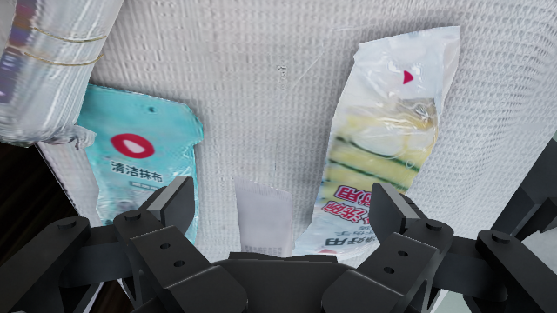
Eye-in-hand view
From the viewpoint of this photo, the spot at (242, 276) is 79 mm away.
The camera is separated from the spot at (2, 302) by 67 mm.
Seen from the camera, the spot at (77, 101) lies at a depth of 307 mm.
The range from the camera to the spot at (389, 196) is 128 mm.
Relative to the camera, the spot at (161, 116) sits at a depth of 349 mm.
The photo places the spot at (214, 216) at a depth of 477 mm.
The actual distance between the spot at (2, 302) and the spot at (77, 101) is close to 292 mm.
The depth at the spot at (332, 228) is 399 mm.
